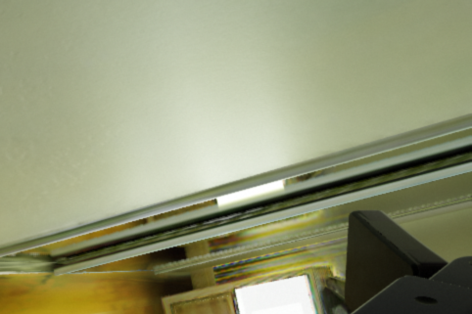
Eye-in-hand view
Q1. sideways offset pixel x=124, y=34 vs gripper
Answer in a sentence.
A1. The lateral offset of pixel x=124, y=34 from the gripper fingertips is 2.7 centimeters to the left.

Q2. Determine, in the wrist camera frame, whether the TCP must shift up or down to point straight at pixel x=124, y=34. Answer in a sentence.
A2. Per the wrist feed, pointing the jaws at pixel x=124, y=34 needs a move up.

Q3. How far to go forward till I'm level with pixel x=124, y=34? Answer in a sentence.
A3. Counting only the direction the gripper points, pixel x=124, y=34 is ahead of the jaw tips by 38.1 centimeters.

